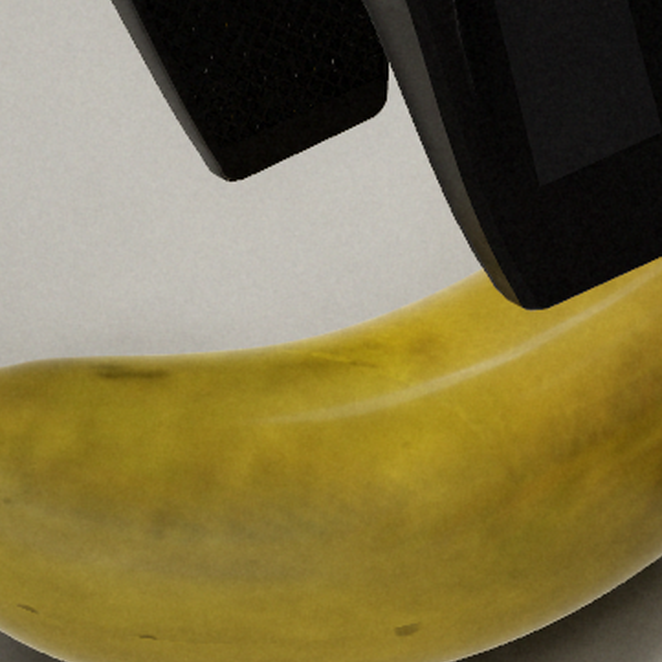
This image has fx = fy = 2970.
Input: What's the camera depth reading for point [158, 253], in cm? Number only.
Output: 38.9
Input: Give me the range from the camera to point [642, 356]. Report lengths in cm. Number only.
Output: 31.9
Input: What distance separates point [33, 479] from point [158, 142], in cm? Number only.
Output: 10.9
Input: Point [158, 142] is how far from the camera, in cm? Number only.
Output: 40.8
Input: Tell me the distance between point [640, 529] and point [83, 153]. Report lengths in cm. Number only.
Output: 11.5
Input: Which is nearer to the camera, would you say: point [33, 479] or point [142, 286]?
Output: point [33, 479]
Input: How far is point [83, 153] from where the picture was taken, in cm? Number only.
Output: 40.6
